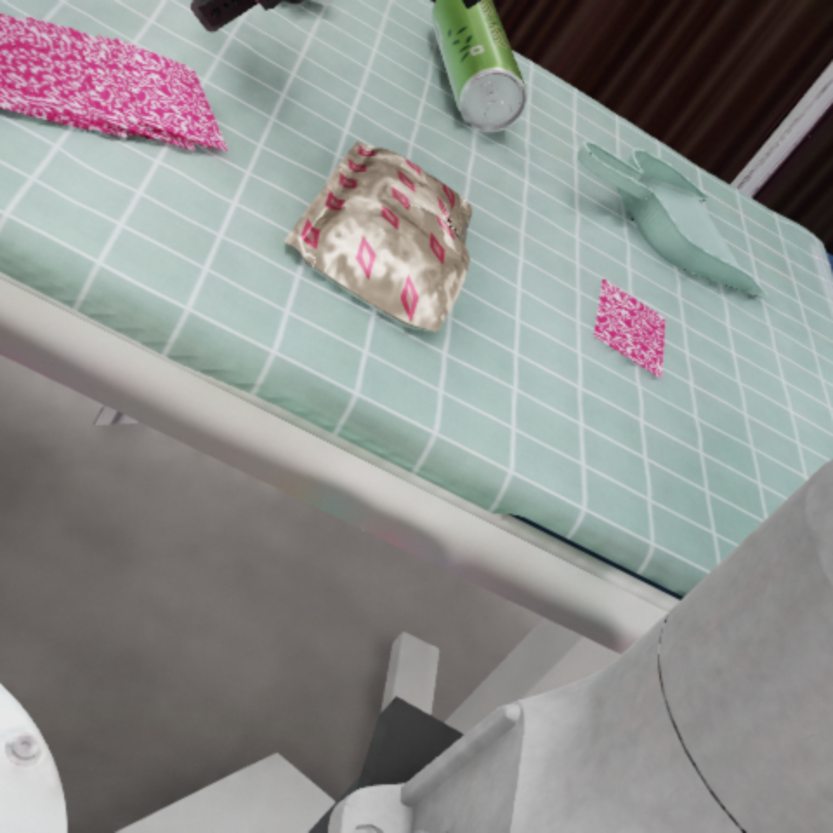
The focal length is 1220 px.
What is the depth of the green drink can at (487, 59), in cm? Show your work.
Physical size ≈ 5.3 cm
Opposite edges: (447, 71), (513, 52)
Apparent size = √((513 − 447)² + (71 − 52)²) = 69 px
Distance from the camera = focal length × physical size ÷ apparent size = 1220 × 5.3 ÷ 69 = 93.7 cm
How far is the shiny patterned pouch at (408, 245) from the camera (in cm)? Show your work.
Physical size ≈ 9.9 cm
Opposite edges: (321, 189), (464, 281)
Apparent size = √((464 − 321)² + (281 − 189)²) = 170 px
Distance from the camera = focal length × physical size ÷ apparent size = 1220 × 9.9 ÷ 170 = 71.0 cm
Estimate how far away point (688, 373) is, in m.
0.854
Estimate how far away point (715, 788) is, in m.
0.333
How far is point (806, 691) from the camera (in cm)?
31.2
